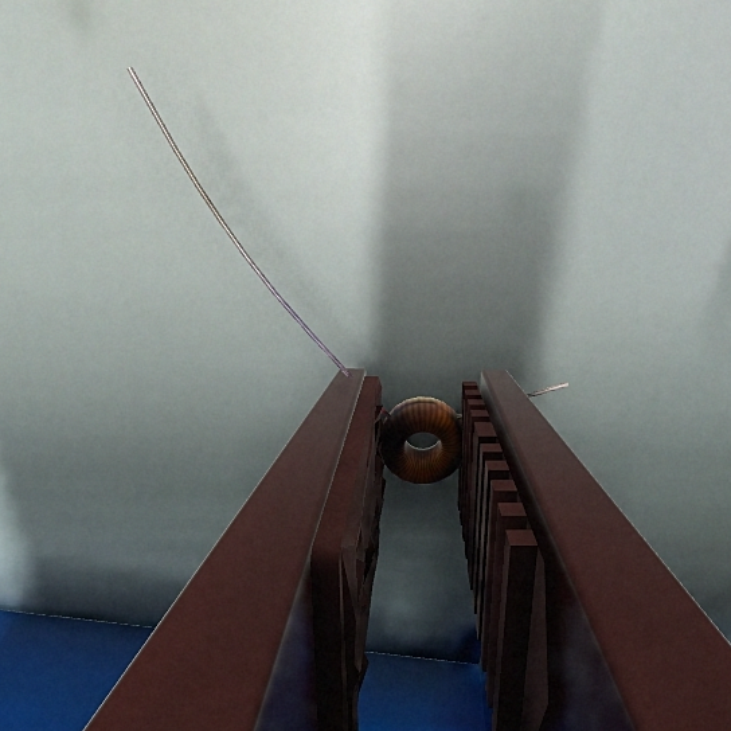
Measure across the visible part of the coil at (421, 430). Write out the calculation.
Physical size: about 1.3 cm
Edges: (419, 485), (423, 397)
Apparent size = sqrt((423 - 419)^2 + (485 - 397)^2) = 88 px
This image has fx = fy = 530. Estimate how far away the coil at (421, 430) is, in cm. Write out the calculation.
Distance = focal length * physical size / apparent size = 530 * 1.3 / 88 = 7.8 cm
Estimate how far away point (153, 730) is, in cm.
2.3
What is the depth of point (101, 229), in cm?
8.1
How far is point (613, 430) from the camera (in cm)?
9.6
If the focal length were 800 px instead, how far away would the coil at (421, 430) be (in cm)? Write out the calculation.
Distance = focal length * physical size / apparent size = 800 * 1.3 / 88 = 11.8 cm
